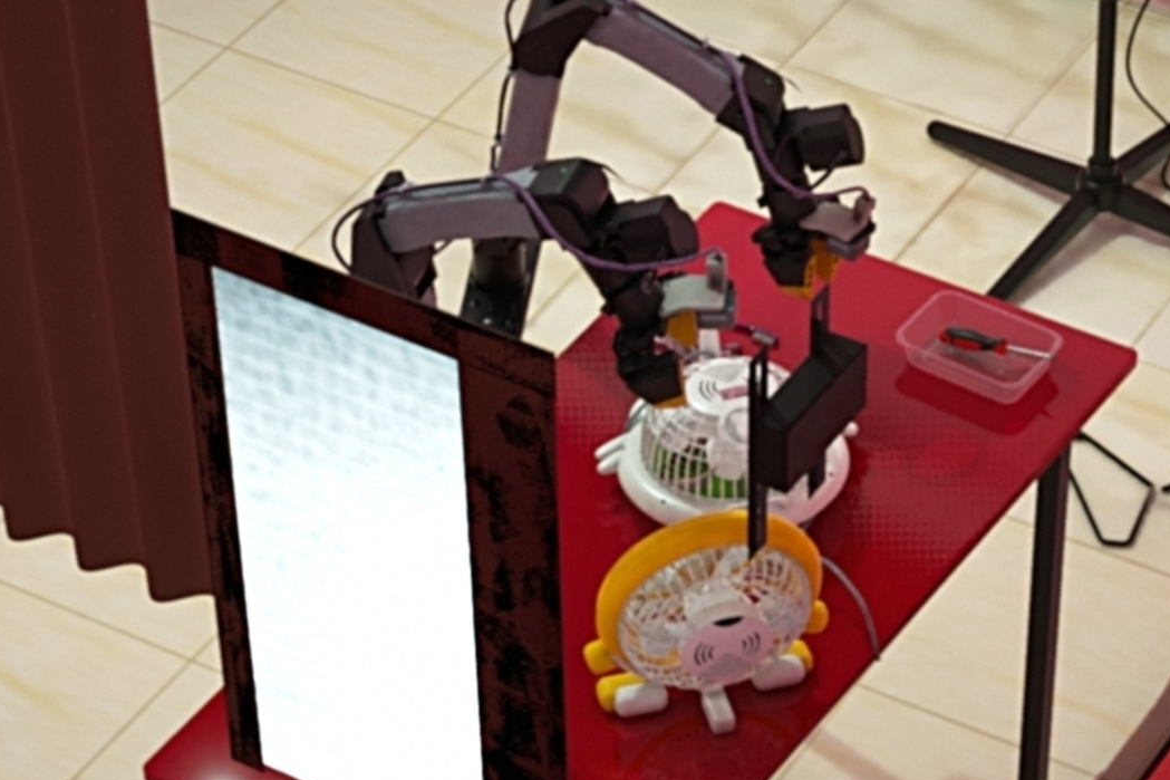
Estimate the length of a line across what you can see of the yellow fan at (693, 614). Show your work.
True span ≈ 21.7 cm
Endpoints: (598, 597), (799, 633)
Span in the image = √((799 − 598)² + (633 − 597)²) = 204 px
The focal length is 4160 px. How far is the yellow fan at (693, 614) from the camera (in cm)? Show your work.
Depth = focal length × true span / span in the image = 4160 × 21.7 / 204 = 442.5 cm
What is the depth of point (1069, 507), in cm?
578.7
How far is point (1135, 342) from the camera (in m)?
6.059
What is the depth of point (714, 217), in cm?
509.9
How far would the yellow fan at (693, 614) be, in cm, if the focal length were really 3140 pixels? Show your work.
Depth = focal length × true span / span in the image = 3140 × 21.7 / 204 = 334.0 cm
